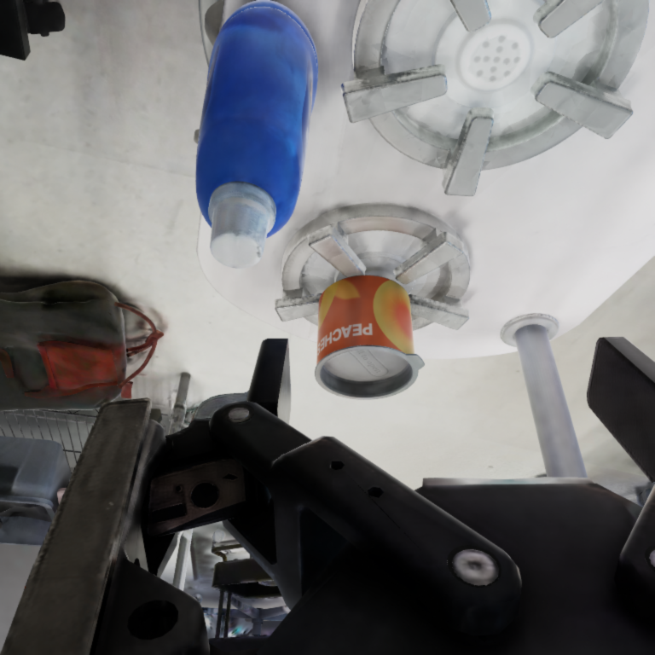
<question>What's the z-distance of the backpack located at (87, 366) from the camera?</question>
<answer>108.3 cm from the camera.</answer>
<question>How much further from the lens than the spot at pixel (155, 642) is the blue detergent bottle located at (250, 130)?</question>
<answer>14.0 cm.</answer>
<question>Find the depth of the metal can located at (359, 299).</question>
<answer>Looks like 35.5 cm.</answer>
<question>Checking: how far is the blue detergent bottle located at (250, 130) from the metal can located at (359, 299)?</question>
<answer>I'd say 16.6 cm.</answer>
